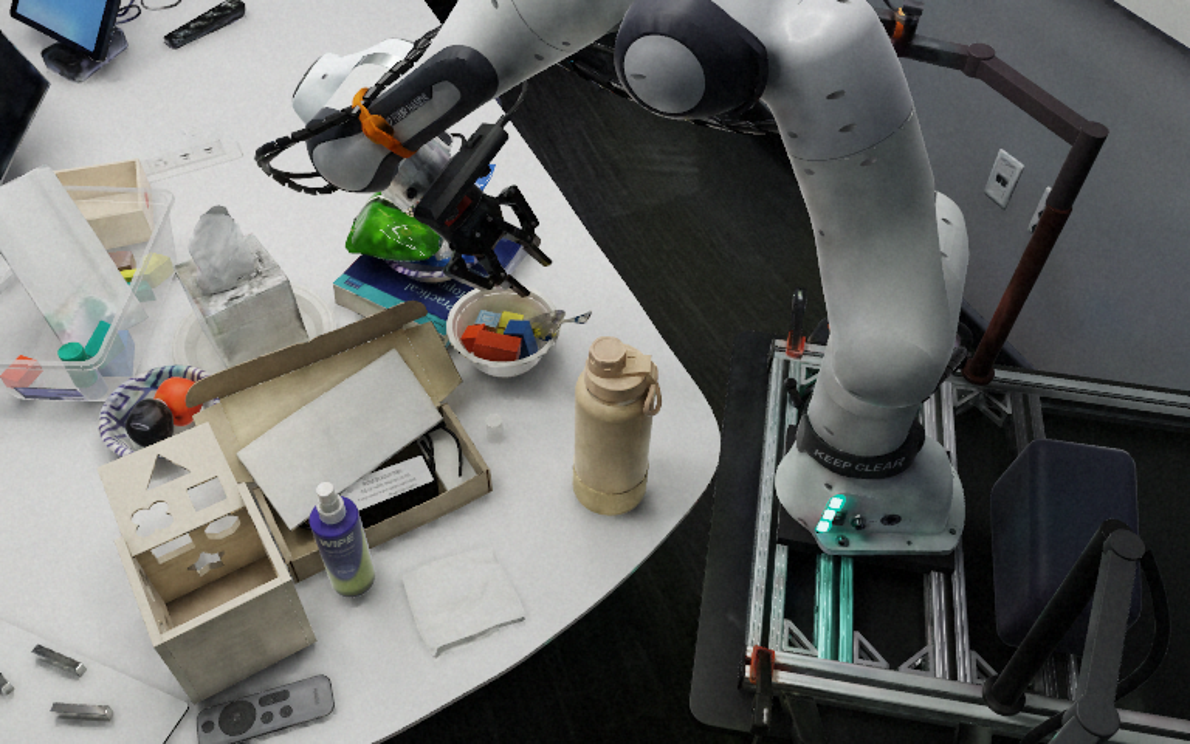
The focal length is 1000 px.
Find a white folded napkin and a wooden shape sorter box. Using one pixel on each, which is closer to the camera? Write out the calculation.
White folded napkin: at (462, 603), depth ≈ 115.8 cm
Wooden shape sorter box: at (222, 639), depth ≈ 102.3 cm
Depths: 102.3 < 115.8
Closer: wooden shape sorter box
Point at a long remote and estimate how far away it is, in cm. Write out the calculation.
Location: (213, 20)
Edge pixels: (164, 41), (244, 4)
Span in the image = √((244 - 164)² + (41 - 4)²) = 88 px
Real span ≈ 16.8 cm
Depth = focal length · real span / span in the image = 1000 · 16.8 / 88 = 190.9 cm
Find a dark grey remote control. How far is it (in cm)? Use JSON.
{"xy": [306, 707], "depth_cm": 107.1}
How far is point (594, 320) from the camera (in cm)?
145.9
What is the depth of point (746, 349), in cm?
142.6
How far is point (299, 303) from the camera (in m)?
1.456
